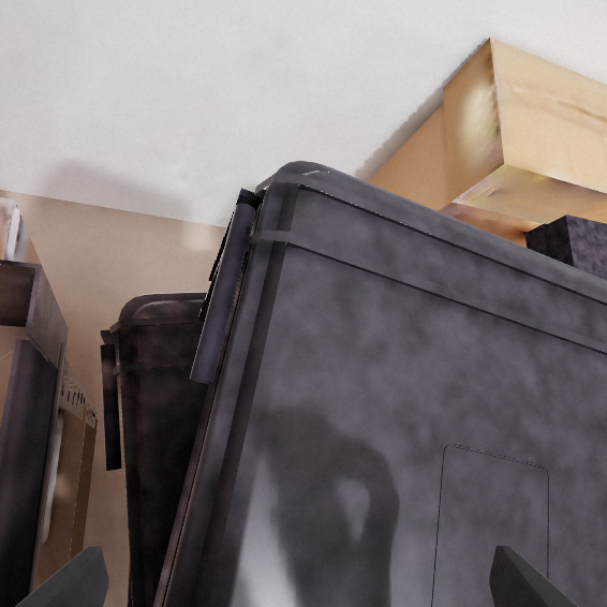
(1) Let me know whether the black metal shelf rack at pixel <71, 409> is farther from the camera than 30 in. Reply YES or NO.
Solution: NO
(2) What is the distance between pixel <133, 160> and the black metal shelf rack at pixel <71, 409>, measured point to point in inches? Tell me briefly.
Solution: roughly 26.3 in
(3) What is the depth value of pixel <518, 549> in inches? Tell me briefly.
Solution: 6.4 in.
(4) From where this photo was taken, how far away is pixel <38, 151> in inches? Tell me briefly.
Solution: It's 37.3 in away.
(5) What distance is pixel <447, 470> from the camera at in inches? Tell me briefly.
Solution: 6.3 in, roughly.
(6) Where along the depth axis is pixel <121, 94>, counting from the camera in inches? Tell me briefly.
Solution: Close to 31.3 in.
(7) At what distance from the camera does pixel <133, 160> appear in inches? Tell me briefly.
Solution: Somewhere near 38.3 in.
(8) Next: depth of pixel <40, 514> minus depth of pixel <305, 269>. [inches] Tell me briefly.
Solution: It's 3.5 in farther away.
